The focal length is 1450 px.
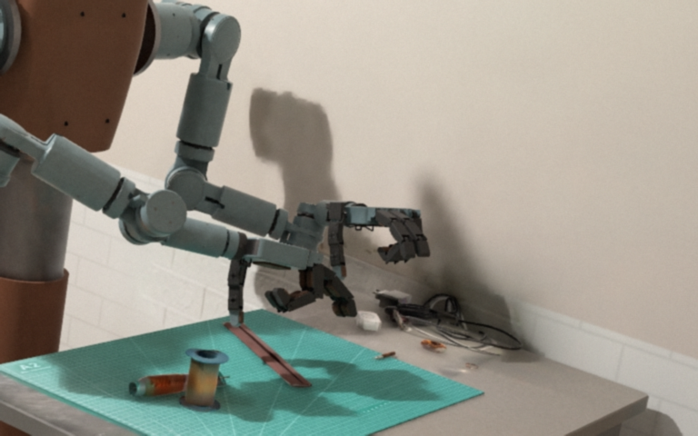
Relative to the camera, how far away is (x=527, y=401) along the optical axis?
228.2cm

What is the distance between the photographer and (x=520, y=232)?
8.456 feet

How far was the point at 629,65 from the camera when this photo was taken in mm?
2435

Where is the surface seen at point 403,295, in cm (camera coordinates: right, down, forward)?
(10.1, 14.3, 265.9)

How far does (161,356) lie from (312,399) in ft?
0.805

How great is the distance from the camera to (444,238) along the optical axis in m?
2.667

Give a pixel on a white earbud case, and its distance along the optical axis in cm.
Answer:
(363, 317), 249.8 cm

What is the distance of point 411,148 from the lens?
2.691 metres

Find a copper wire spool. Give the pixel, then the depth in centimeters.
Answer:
(198,394), 199.1 centimeters

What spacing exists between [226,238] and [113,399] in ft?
0.960

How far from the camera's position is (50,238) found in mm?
2395

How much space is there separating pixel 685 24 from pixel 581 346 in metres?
0.583

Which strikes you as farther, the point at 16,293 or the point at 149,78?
the point at 149,78

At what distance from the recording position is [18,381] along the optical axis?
6.504 feet

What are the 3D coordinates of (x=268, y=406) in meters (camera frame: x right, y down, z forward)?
(-0.114, 0.267, 2.050)

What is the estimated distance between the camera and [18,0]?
7.240ft

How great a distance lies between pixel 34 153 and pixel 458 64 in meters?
0.939

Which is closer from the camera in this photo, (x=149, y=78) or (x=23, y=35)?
(x=23, y=35)

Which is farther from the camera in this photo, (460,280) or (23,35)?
(460,280)

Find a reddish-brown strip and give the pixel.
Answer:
(290, 372)
